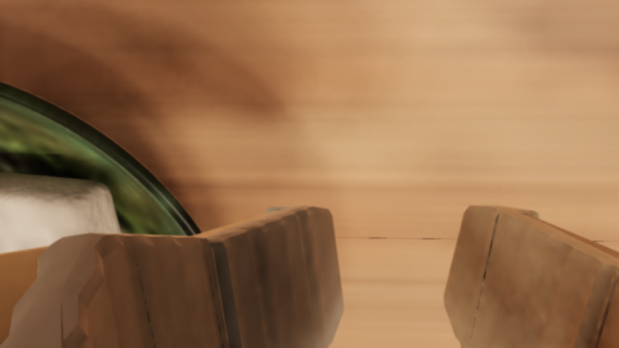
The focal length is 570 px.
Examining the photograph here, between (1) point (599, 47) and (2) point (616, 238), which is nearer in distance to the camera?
(1) point (599, 47)

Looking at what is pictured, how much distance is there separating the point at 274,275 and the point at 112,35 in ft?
0.461

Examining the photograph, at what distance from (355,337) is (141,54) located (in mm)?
153

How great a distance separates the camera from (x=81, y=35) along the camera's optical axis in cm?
20.1

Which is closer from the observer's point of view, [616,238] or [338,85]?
[338,85]

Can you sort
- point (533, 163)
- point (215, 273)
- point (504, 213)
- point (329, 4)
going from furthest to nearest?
point (533, 163), point (329, 4), point (504, 213), point (215, 273)

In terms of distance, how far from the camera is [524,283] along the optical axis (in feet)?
0.316

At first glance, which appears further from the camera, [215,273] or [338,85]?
[338,85]

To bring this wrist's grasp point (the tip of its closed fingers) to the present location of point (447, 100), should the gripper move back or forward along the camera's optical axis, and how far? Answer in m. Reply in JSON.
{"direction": "forward", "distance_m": 0.076}

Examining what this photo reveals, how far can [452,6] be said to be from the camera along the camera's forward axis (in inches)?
7.51

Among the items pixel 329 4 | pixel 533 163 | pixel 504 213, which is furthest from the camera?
pixel 533 163

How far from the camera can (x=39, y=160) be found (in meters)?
0.211

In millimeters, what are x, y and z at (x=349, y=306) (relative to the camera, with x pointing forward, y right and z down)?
(250, 18, 58)

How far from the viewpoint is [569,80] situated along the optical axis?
0.657 feet

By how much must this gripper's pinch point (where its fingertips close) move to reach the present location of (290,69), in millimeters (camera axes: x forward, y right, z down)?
(73, -23, -57)

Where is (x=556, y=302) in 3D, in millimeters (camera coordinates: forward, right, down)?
(86, 37, 20)

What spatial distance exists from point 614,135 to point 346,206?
0.103m

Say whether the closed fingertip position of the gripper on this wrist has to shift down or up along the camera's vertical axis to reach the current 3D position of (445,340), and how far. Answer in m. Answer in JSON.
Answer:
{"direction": "down", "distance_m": 0.056}

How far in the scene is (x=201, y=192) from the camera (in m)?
0.227

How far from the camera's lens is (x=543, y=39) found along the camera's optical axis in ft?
0.637

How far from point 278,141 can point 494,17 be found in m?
0.088

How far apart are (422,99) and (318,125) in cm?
3.9

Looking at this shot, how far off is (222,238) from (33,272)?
1.45 inches

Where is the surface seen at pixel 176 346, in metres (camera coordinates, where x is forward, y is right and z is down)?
(0.064, -0.015, 0.020)

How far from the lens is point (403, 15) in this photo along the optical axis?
7.60 inches

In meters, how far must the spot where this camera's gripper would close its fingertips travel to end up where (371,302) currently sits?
0.125

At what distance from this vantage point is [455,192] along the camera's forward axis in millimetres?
222
